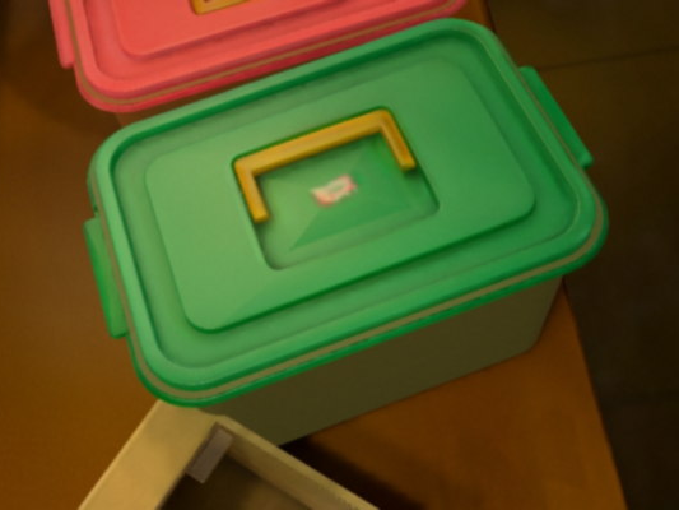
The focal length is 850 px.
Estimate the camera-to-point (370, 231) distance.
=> 60.2 centimetres
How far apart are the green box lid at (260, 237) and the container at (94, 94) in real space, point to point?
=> 19.7 centimetres
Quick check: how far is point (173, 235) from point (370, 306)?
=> 15.0 centimetres
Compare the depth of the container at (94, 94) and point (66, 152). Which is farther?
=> point (66, 152)
